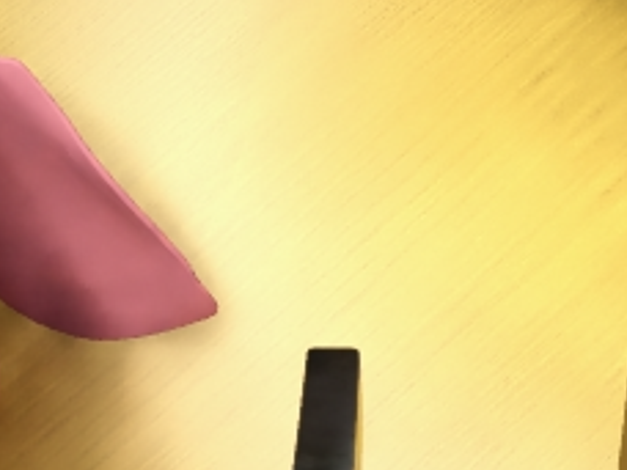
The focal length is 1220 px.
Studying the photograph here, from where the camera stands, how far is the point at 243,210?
0.404 m

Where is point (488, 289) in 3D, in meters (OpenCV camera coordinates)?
(0.057, 0.018, 0.394)

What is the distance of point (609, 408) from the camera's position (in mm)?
385

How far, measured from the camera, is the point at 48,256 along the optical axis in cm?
38.5

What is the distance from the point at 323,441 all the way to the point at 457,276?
25.6 cm

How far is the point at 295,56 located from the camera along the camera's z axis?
412 millimetres

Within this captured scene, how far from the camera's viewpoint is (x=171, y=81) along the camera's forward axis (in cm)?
41.3

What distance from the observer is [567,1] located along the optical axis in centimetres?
40.8

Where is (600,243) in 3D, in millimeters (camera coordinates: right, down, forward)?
(94, 3, 394)

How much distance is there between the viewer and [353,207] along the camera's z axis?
40.2cm

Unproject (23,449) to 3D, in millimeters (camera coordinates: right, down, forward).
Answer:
(-93, 69, 396)

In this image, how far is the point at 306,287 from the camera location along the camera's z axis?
1.307 ft

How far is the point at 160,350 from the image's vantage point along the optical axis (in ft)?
1.307

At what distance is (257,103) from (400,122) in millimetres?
48

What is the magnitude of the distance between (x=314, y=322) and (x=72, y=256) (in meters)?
0.079
